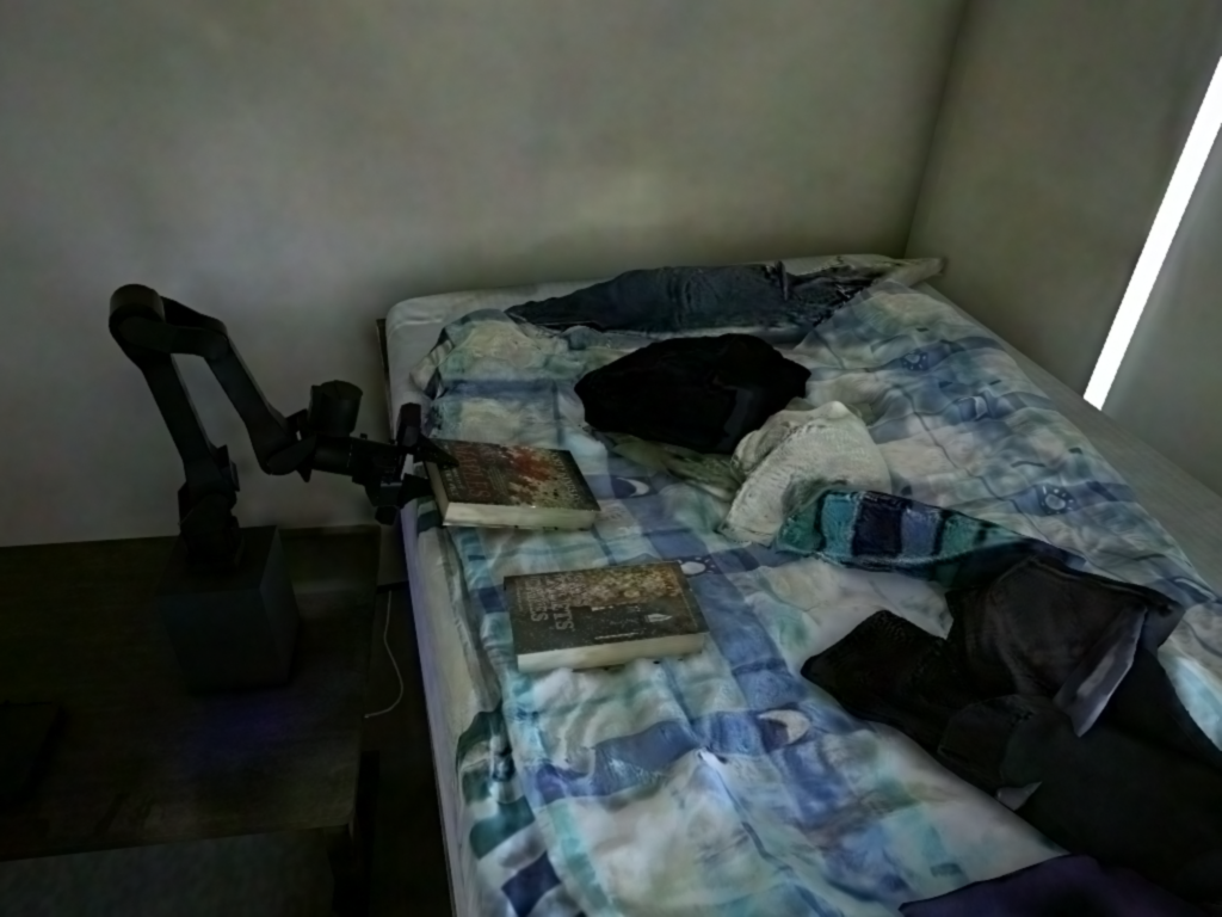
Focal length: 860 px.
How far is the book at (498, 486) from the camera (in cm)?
130.3
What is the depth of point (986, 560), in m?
1.15
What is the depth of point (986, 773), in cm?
93.7
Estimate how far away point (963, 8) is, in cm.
208.5
